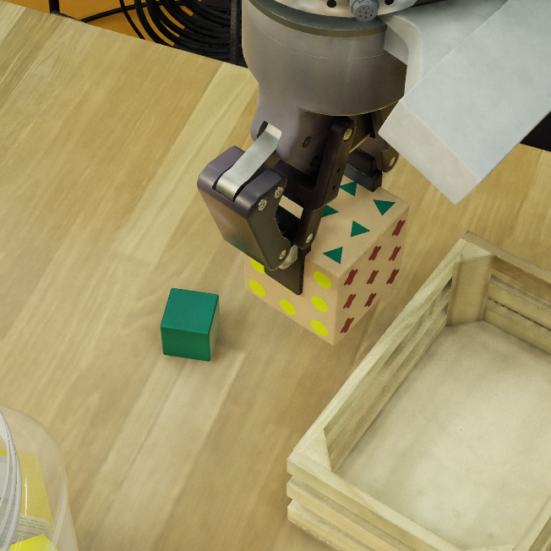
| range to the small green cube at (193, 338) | 718 millimetres |
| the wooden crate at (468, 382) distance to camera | 723 millimetres |
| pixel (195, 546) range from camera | 670 millimetres |
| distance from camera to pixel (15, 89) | 855 millimetres |
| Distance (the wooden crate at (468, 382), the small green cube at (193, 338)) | 141 millimetres |
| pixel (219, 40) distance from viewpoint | 1094 millimetres |
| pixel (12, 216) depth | 793 millimetres |
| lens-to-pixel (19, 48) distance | 877 millimetres |
